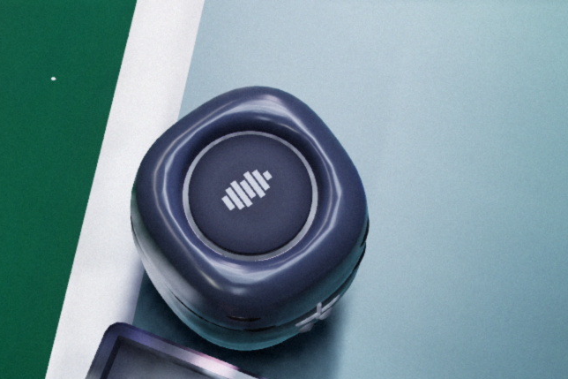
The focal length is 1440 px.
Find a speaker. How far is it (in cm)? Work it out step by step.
Pixel: (249, 192)
Endpoints: (177, 121), (324, 318)
Size in the image = sqrt((324 - 177)^2 + (318 - 121)^2) = 246 px
True size: about 12.6 cm
Depth = focal length * true size / size in the image = 1440 * 12.6 / 246 = 73.8 cm
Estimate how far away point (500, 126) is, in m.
0.845
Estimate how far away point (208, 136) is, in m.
0.705
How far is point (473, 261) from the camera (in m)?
0.827
